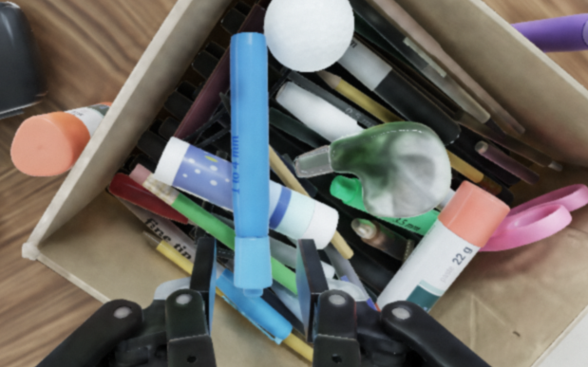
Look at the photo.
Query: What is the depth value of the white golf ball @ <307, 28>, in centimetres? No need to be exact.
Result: About 19 cm.
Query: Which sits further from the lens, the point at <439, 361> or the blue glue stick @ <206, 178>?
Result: I'd go with the blue glue stick @ <206, 178>.
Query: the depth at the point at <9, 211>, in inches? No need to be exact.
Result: Maybe 11 in.
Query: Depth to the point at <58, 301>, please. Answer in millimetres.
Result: Its depth is about 308 mm.
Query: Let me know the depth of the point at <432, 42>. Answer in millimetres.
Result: It's roughly 234 mm from the lens.
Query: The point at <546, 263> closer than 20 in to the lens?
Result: yes
